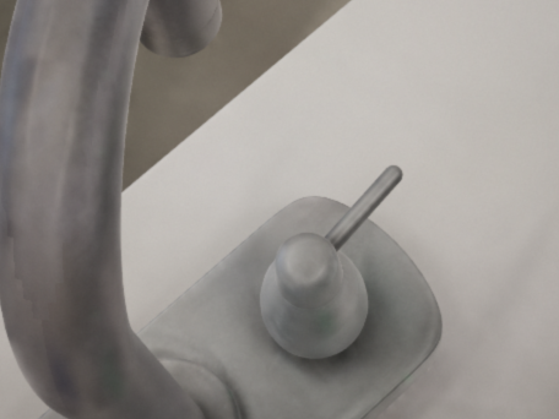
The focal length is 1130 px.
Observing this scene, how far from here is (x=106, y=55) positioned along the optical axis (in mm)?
166

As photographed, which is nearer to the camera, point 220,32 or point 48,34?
point 48,34

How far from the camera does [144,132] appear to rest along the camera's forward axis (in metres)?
1.307

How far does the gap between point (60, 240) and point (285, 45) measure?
118.4 centimetres

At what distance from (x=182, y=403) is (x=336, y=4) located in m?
1.141

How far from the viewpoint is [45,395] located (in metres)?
0.186

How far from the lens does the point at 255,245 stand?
0.306 meters

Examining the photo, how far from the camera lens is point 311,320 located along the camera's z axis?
268 millimetres

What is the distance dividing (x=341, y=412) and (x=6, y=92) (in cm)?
15.4

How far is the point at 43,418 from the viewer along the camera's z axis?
29.5cm

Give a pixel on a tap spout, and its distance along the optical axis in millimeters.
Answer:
(64,186), 163 millimeters

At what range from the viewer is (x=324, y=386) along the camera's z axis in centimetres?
29.3

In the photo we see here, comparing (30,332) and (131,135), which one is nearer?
(30,332)

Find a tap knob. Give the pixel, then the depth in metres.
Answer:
(332,309), 0.267 metres

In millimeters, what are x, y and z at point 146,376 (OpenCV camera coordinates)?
(-24, 30, 204)

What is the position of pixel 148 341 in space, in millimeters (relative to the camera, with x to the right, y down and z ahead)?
(-35, 35, 300)

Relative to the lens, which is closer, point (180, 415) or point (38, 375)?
point (38, 375)

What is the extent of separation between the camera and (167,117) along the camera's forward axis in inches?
51.62
